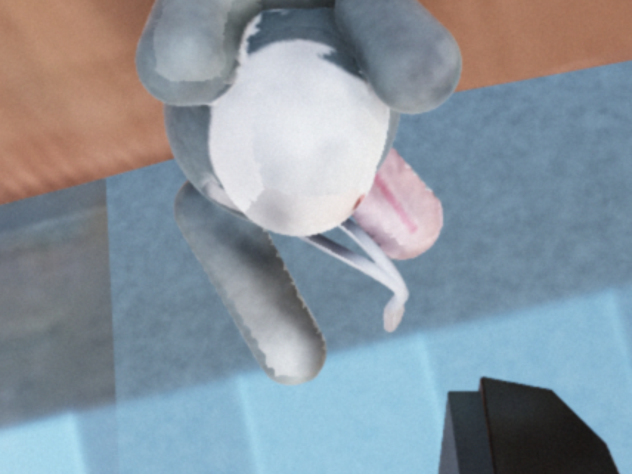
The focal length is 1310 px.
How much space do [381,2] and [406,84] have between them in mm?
12

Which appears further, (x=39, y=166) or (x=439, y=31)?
(x=39, y=166)

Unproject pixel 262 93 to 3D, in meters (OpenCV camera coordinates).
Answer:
(-0.007, -0.018, 0.161)

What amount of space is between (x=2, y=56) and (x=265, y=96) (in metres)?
0.065

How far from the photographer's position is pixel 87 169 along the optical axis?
9.09 inches

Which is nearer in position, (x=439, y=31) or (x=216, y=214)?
(x=439, y=31)

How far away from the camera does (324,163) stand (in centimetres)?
15.8

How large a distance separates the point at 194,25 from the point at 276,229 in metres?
0.028

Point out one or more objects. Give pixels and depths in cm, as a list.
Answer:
- grey plush toy [306,151]: 15.7 cm

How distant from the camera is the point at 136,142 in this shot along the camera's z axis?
0.743 feet

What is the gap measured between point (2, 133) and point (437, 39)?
0.091 m

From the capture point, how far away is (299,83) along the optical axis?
161 mm

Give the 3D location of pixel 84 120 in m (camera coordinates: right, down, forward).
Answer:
(-0.039, -0.020, 0.221)

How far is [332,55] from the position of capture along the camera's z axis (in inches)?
6.49

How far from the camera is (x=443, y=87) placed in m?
0.162

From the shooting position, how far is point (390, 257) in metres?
0.212

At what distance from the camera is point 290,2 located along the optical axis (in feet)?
0.563
